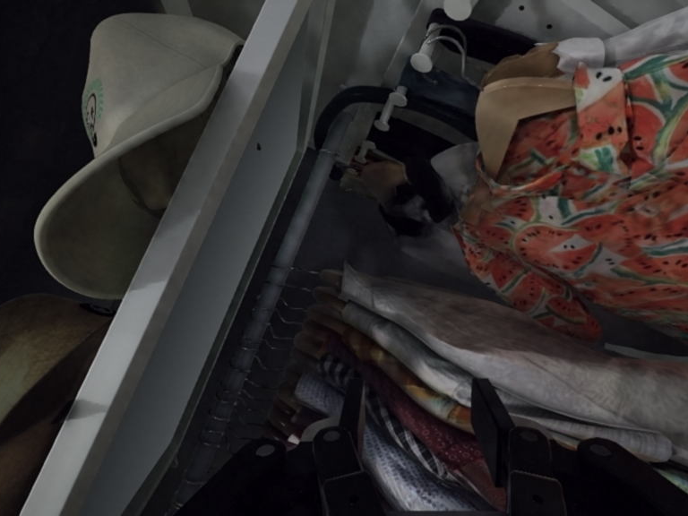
the dark red shirt seen at (458, 443) L/R of the gripper ... right
fingertip approach distance the plaid shirt seen at (451, 415) (mm) ... 181
Euclidean distance to the black curved tube seen at (343, 97) from fingertips (mm) ... 425
the plaid shirt seen at (451, 415) vertical misalignment, end effector frame (mm; use signs: + is down) ... +121
in-plane offset from the gripper's centerline to the surface at (198, 29) (mm; use signs: + is right and down) ... (-139, -201)
the pale white shirt seen at (581, 381) distance along gripper axis (mm) ... 190
